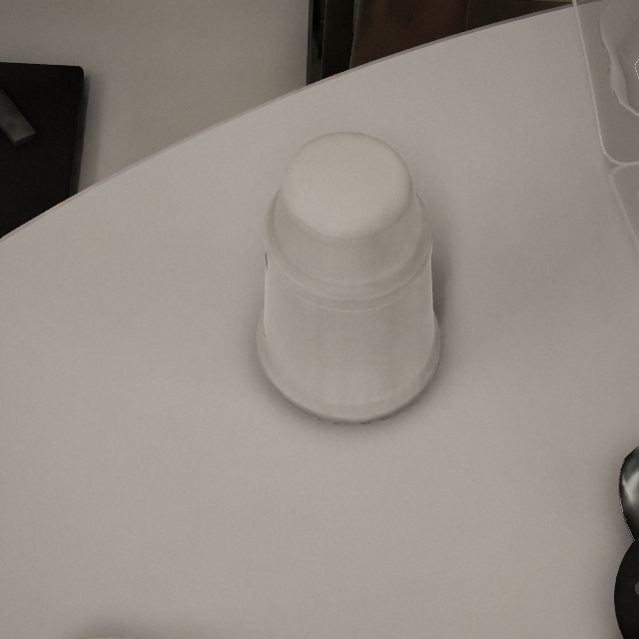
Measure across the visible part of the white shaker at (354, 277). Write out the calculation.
Actual size ≈ 3.8 cm
Edges: (265, 277), (431, 277)
Apparent size = 431 - 265 = 166 px
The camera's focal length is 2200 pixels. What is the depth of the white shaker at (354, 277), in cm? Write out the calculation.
Distance = focal length · actual size / apparent size = 2200 · 3.8 / 166 = 50.4 cm
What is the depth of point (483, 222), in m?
0.568
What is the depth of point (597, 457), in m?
0.534
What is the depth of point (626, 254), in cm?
56.4
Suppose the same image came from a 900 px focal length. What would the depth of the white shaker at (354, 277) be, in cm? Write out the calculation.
Distance = focal length · actual size / apparent size = 900 · 3.8 / 166 = 20.6 cm
